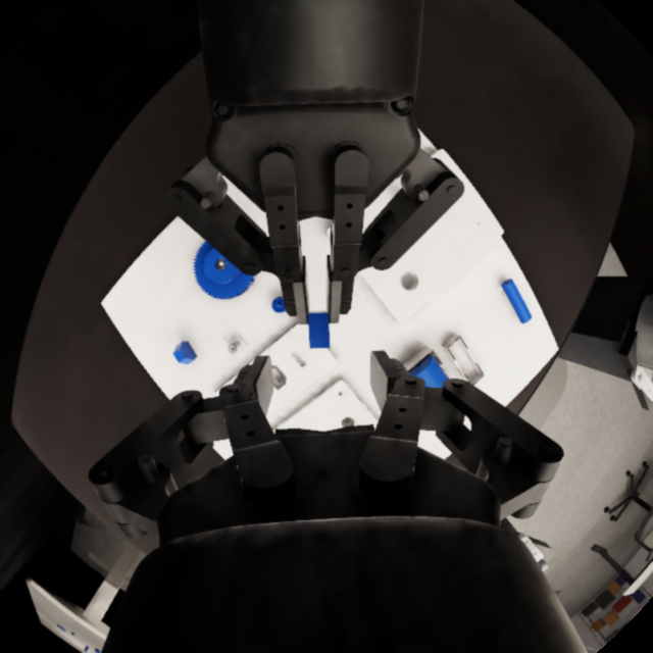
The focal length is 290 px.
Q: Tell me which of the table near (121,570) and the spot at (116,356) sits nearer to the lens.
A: The spot at (116,356)
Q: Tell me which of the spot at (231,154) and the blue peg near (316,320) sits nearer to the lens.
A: The spot at (231,154)
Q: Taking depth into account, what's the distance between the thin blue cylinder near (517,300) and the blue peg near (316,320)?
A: 22.4 cm
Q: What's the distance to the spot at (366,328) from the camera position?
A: 27.0 cm
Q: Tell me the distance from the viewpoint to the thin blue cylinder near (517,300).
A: 25.8 cm
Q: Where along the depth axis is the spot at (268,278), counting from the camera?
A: 26.2 cm
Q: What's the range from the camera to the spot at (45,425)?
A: 28.0 cm
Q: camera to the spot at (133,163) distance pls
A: 24.5 cm
